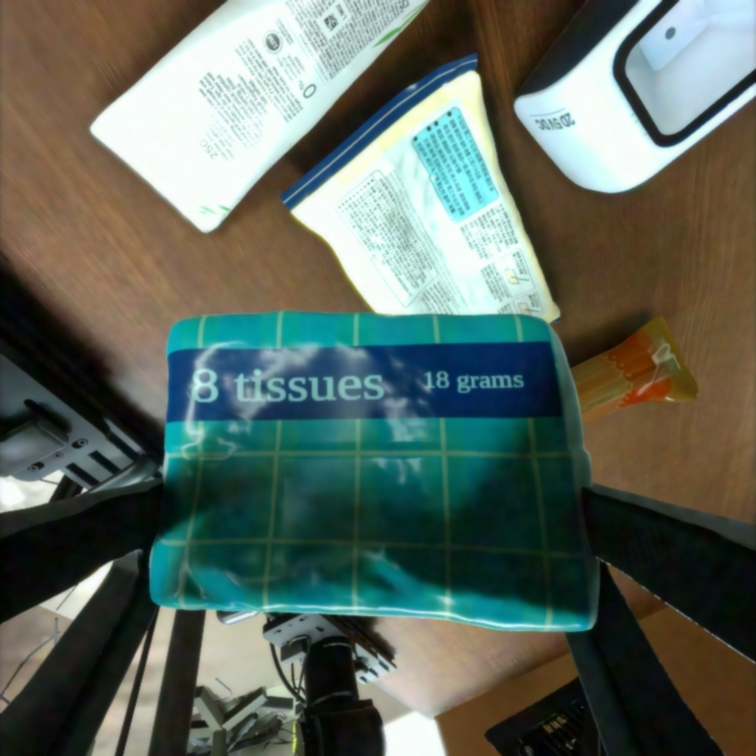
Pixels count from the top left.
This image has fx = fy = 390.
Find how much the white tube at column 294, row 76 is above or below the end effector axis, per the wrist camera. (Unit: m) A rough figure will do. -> up 0.14
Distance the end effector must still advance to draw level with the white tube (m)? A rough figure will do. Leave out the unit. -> 0.16
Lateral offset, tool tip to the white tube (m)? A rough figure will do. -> left 0.04
